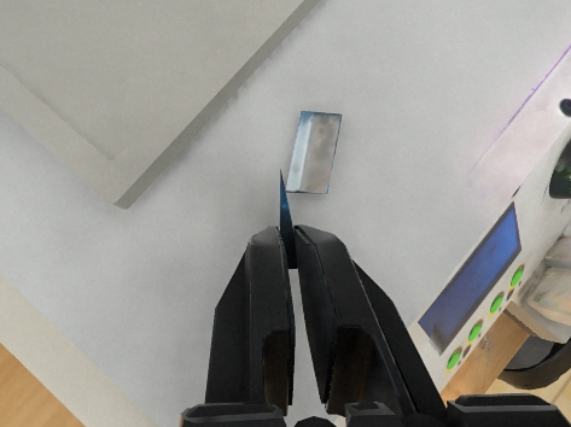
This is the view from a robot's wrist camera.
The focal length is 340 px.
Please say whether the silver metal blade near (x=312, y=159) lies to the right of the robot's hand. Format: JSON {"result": true}
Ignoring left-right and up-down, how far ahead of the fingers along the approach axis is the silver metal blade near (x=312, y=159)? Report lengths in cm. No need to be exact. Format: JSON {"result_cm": 5}
